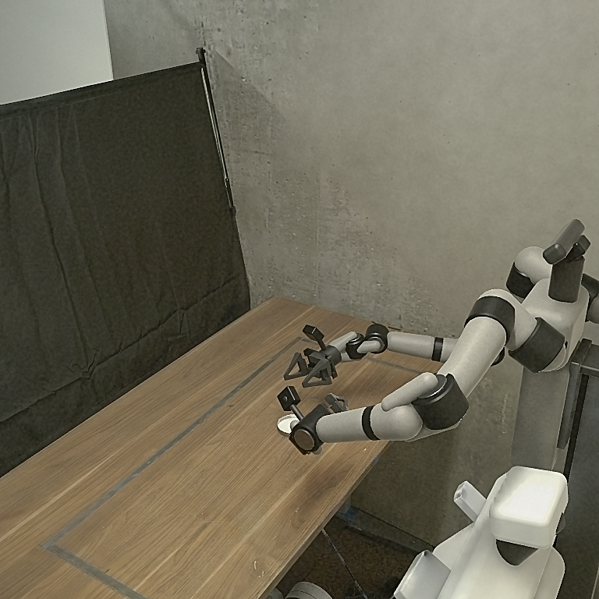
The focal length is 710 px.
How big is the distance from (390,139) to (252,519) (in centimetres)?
117.5

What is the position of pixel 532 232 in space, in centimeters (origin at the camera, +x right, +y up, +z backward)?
(65.2, 18.7, -199.3)

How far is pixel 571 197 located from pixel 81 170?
1324 millimetres

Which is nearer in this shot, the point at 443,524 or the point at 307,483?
the point at 307,483

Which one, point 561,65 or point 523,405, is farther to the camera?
point 561,65

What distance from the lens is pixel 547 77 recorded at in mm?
1820

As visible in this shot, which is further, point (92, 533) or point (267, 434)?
point (267, 434)

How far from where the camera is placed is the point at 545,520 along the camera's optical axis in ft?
4.380

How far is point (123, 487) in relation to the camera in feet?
5.496

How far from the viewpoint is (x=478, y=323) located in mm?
1320

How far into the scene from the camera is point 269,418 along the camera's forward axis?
191.5cm

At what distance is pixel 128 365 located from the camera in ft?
7.025

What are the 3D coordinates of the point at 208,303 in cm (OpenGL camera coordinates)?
(-31.2, -1.2, -244.4)

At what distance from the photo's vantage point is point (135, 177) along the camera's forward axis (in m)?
2.123

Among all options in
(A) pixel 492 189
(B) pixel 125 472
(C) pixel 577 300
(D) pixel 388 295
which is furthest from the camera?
(D) pixel 388 295

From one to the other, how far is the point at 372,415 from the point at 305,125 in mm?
1263

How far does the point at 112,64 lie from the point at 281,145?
0.784m

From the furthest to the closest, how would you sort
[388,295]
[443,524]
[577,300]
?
[443,524], [388,295], [577,300]

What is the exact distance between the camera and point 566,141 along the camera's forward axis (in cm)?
185.2

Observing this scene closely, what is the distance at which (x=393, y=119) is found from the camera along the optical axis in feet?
6.883

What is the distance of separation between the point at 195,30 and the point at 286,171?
0.559 metres

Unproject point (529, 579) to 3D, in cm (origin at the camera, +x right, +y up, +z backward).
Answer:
(47.6, -57.9, -147.5)

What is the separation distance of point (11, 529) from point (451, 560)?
97.6 centimetres
